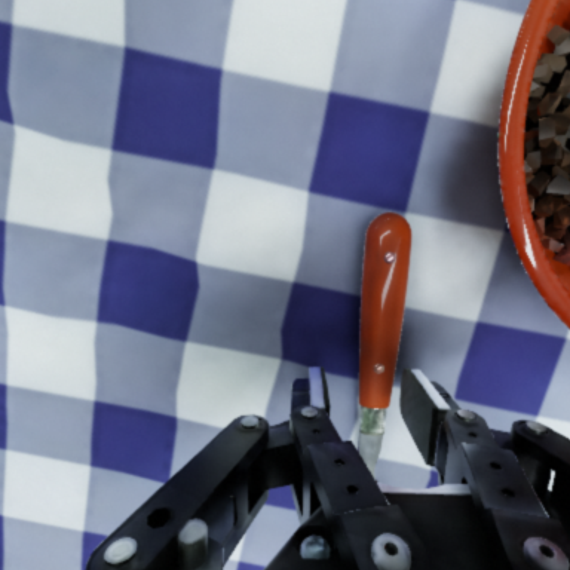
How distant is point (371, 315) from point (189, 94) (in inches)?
4.75

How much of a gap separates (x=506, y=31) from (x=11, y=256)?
23.3 centimetres

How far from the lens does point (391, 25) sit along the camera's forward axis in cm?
15.1

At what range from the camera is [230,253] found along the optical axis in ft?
0.567

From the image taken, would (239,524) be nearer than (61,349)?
Yes

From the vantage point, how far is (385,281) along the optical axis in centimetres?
15.7

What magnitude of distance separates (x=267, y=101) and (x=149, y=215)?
71 millimetres

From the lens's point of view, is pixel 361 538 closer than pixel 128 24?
Yes

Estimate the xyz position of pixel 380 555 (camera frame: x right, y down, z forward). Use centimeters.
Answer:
(1.6, 4.4, 5.8)

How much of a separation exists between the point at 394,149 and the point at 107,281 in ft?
0.465

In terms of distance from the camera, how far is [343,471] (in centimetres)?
8.3

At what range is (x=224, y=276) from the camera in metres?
0.175

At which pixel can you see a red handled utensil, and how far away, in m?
[397, 256], 0.155 m

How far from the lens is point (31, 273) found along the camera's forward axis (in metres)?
0.181

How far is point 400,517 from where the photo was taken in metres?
0.067

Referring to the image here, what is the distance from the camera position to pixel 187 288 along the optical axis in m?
0.177

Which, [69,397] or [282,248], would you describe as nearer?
[282,248]

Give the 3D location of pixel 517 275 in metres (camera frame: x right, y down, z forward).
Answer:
(0.105, -0.004, 0.165)
